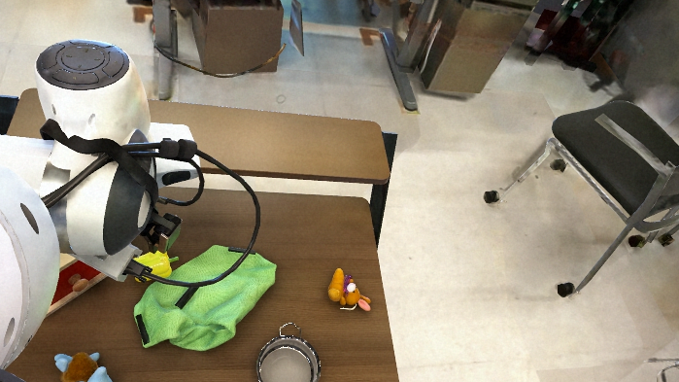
Please report the distance between the lens and the steel pot at (294, 364). Use centimetres. Answer in a sentence.

The distance from the camera to the steel pot at (294, 364) is 81.9 cm.

Please report the distance between the lens and point (329, 288). Use centimetres. Answer in a sentence.

The distance from the camera to point (329, 288) is 89.2 cm.

Please report the distance between the lens and the orange plush toy at (344, 291). Use centimetres. Answer in a sentence.

The distance from the camera to the orange plush toy at (344, 291) is 88.4 cm.

